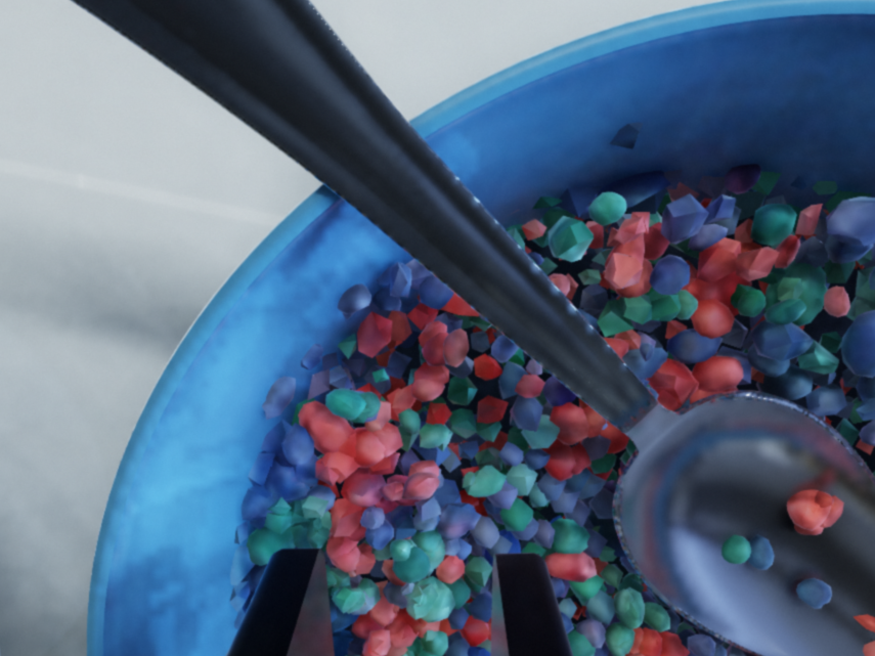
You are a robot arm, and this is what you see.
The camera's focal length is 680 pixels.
sideways offset of the spot at pixel (870, 354) from fingertips: 6.6 centimeters right
the spot at pixel (870, 354) forward separation from the gripper tips along the gripper's pointing direction: 1.5 centimeters
remaining TCP advance to the spot at pixel (684, 86): 0.7 centimeters
sideways move to the spot at pixel (684, 86): 3.3 centimeters right
